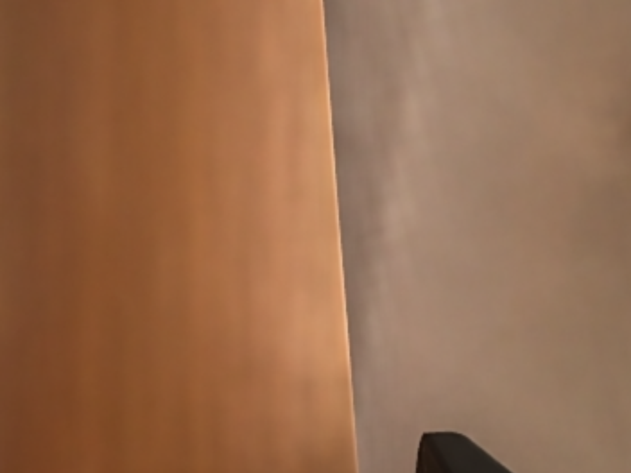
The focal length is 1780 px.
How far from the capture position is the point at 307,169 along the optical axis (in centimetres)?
11.5

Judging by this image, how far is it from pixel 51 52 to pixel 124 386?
0.021 meters

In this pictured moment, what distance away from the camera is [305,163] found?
115mm

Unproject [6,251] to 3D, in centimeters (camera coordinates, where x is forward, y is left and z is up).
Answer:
(11.3, 2.0, -0.1)

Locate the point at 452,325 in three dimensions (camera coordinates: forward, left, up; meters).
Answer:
(0.150, -0.011, -0.007)

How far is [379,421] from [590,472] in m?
0.021

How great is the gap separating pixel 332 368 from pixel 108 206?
0.066 feet

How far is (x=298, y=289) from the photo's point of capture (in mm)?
115

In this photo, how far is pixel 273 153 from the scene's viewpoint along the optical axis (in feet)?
0.369

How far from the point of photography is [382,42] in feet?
0.468

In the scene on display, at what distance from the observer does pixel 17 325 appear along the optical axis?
11.3cm

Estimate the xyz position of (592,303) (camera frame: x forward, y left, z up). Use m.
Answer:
(0.154, -0.023, -0.006)

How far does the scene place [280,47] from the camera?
0.368ft

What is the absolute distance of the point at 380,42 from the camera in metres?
0.143

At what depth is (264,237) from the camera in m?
0.113
